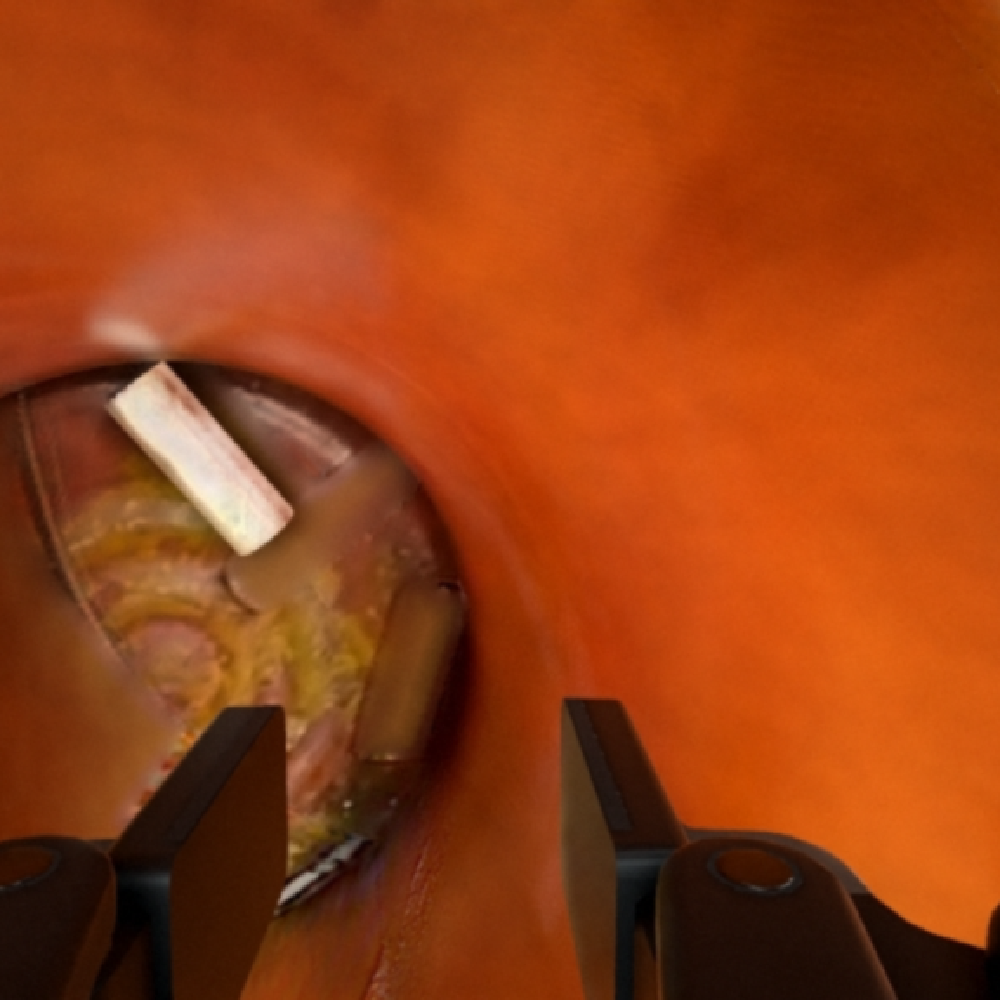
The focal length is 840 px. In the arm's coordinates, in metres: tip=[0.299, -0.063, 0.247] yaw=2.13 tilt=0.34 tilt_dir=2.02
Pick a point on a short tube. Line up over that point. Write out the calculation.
Short tube: at (183, 459)
Where the gripper would land: (268, 539)
Offset right in the picture ≈ -0.024 m
Offset up in the picture ≈ 0.026 m
Picture right, in the arm's axes = (cos(yaw), sin(yaw)) = (cos(2.13), sin(2.13)) = (-0.531, 0.848)
Picture up, in the arm's axes = (-sin(yaw), cos(yaw)) = (-0.848, -0.531)
Move = offset right × picture right + offset up × picture up = -0.024 × (-0.531, 0.848) + 0.026 × (-0.848, -0.531) = (-0.009, -0.034) m
Goal = tip + move = (0.299, -0.063) + (-0.009, -0.034) = (0.290, -0.097) m
Length of the move = √((-0.009)² + (-0.034)²) = 0.035 m
Lined up before the move (within 0.02 m)? 0.035 ≥ 0.02, so no
